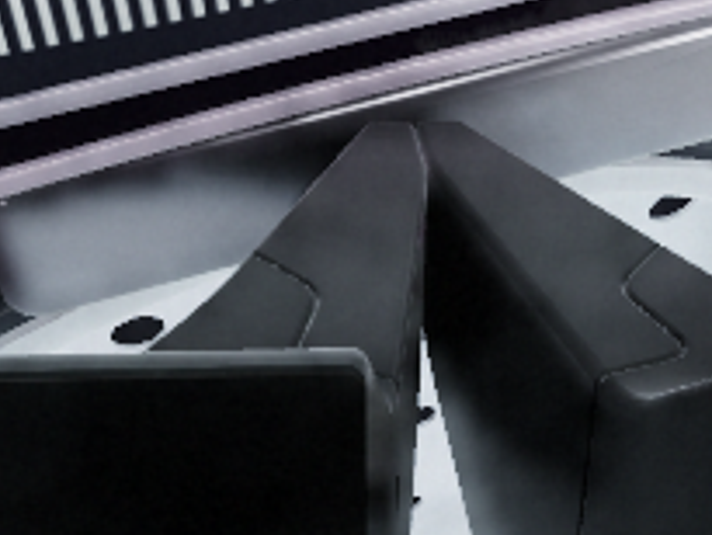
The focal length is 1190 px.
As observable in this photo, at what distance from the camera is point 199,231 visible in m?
0.110

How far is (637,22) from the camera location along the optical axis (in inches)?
4.23

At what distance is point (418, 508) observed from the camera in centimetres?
34.8

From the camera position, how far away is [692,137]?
122mm

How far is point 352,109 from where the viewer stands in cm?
10.8

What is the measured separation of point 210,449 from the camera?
38 mm

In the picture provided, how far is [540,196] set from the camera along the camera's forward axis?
87 mm

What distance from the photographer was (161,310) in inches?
9.03

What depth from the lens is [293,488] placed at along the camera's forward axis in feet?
0.127
